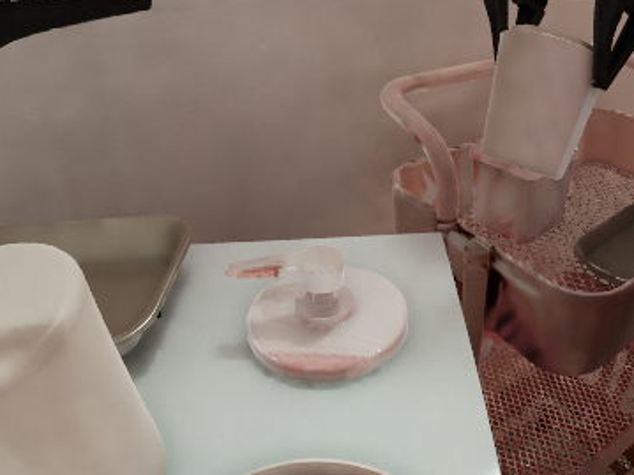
How far into the scene is the pink trolley cart at pixel [581, 339], counting from the camera? Round it. Don't use digits.
Answer: thirty-eight centimetres
Does the gap between the lens and the spot at [290, 272] exceed 37 centimetres? True or false?
Answer: false
The translucent plastic box at pixel [505, 193] or the tapered cylindrical container at pixel [535, 66], which one's closer?
Answer: the tapered cylindrical container
Along the viewing direction, how far away is the spot at [214, 332]? Round it. Don't use digits.
Answer: twenty-four centimetres
Please tell me the depth of the white jar at pixel [69, 422] as seen from the camera. Round it. Don't use digits.
Answer: twelve centimetres
What's the depth of the spot at [152, 237] in this frame? Round it. Don't use digits.
Answer: thirty centimetres
Who's closer to the camera, the spot at [228, 438] or the spot at [203, 115]?
Answer: the spot at [228, 438]
Compared with the spot at [152, 407], is the spot at [128, 39] farther from the camera? True or false?
Answer: true
